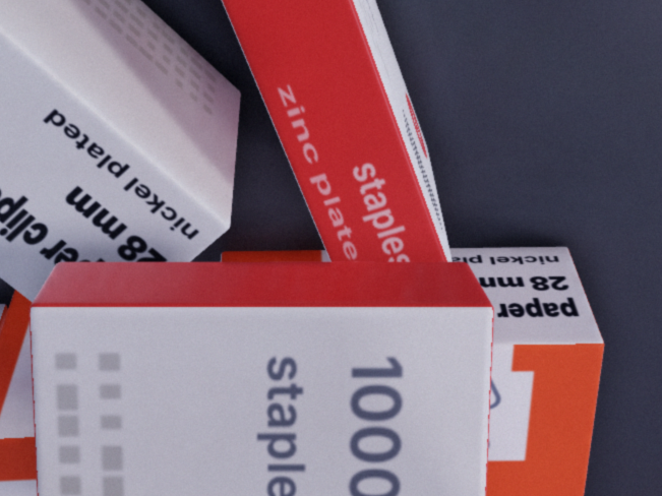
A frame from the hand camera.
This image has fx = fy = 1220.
What's the camera's distance to the point at (508, 386)?
[a] 16.5 cm
[b] 31.6 cm
a
So how far away from us is the point at (11, 200) in this picture?
[a] 13.4 cm
[b] 9.5 cm
a
Judging from the image, how far is the point at (11, 200) from the point at (508, 386)?
[a] 11.2 cm
[b] 17.5 cm
[c] 7.1 cm
[d] 27.5 cm
c
What's the front-to-back distance from the point at (486, 342) to the point at (67, 149), relative to the camera?
[a] 11.2 cm
[b] 3.5 cm
[c] 5.2 cm
[d] 7.6 cm
b
Depth check: which is nearer the camera, the point at (576, 469) or the point at (370, 80)?
[a] the point at (370, 80)
[b] the point at (576, 469)
a
From the camera, how far is the point at (594, 130)?
[a] 17.3 cm
[b] 27.0 cm
[c] 11.1 cm
a
How far is the point at (594, 130) away from the point at (67, 149)?
[a] 13.0 cm
[b] 4.7 cm
[c] 7.9 cm
c
how far between the point at (486, 342) and the point at (370, 80)
[a] 6.6 cm
[b] 4.2 cm
b
